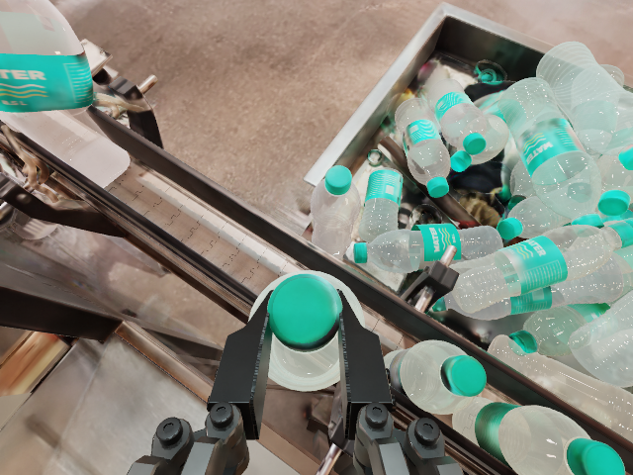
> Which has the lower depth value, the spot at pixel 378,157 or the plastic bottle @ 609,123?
the plastic bottle @ 609,123
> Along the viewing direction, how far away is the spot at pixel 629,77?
61cm
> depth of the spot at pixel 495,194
59cm
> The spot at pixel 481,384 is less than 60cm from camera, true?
yes
